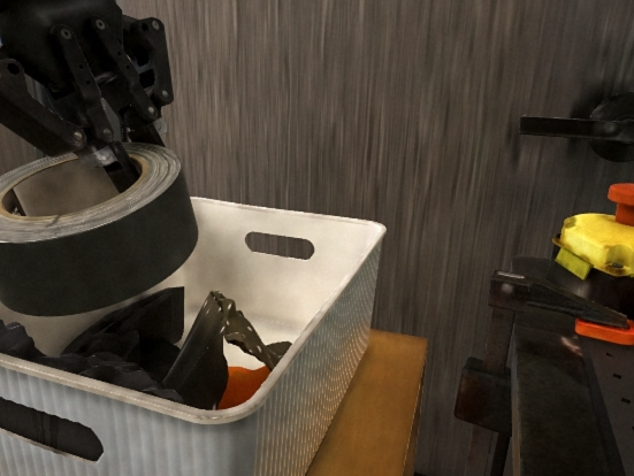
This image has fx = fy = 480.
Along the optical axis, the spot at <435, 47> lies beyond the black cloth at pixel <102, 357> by 25.5 cm.
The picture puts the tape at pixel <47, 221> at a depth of 24.9 cm.
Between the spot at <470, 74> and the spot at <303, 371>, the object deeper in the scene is the spot at <470, 74>.
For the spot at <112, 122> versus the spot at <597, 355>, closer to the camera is the spot at <597, 355>.
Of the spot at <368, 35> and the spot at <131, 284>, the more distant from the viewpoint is the spot at <368, 35>.
